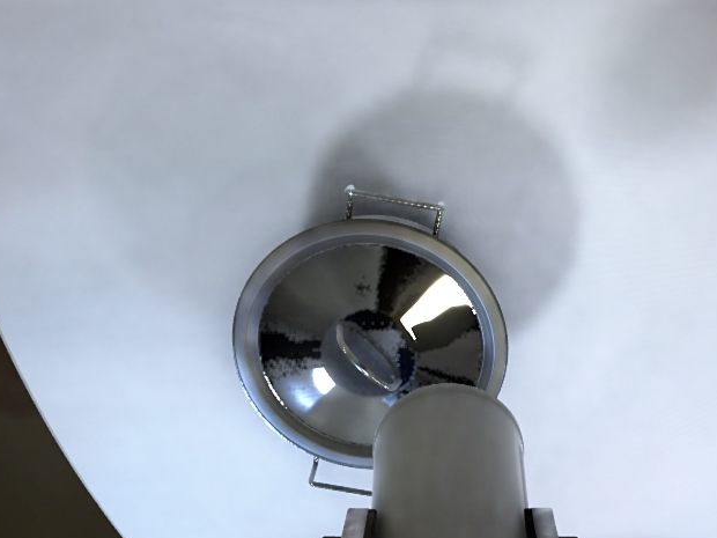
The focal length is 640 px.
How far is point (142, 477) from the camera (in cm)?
30.5
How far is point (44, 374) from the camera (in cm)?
28.1
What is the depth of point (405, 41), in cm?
22.7
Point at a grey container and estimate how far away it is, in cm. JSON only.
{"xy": [450, 433], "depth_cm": 16.0}
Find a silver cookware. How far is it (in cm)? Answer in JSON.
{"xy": [334, 294], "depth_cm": 22.6}
